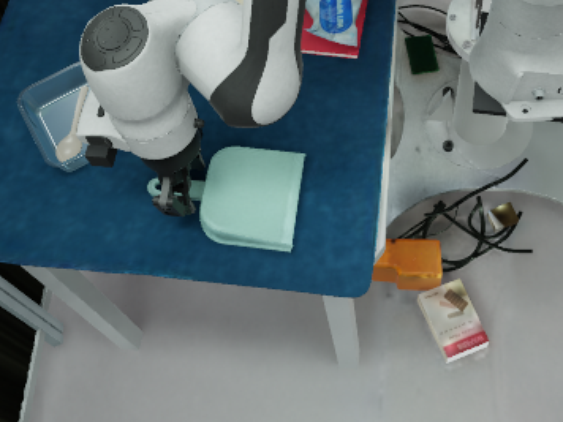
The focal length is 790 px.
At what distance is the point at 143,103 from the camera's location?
78.6 centimetres

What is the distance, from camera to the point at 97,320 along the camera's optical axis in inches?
60.77

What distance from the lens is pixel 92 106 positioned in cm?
89.9

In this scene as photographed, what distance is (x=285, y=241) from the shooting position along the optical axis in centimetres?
101.4

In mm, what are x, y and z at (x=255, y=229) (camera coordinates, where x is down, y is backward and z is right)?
(23, -1022, -32)

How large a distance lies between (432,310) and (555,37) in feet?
2.756

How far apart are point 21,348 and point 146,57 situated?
3.357 ft

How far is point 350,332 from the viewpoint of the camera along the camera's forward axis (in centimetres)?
141.4

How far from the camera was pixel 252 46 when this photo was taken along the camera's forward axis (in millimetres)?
729

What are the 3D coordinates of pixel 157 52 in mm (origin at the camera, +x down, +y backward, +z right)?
(-153, -757, -119)

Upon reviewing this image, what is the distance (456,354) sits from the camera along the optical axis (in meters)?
1.621

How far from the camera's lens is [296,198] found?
3.399 feet
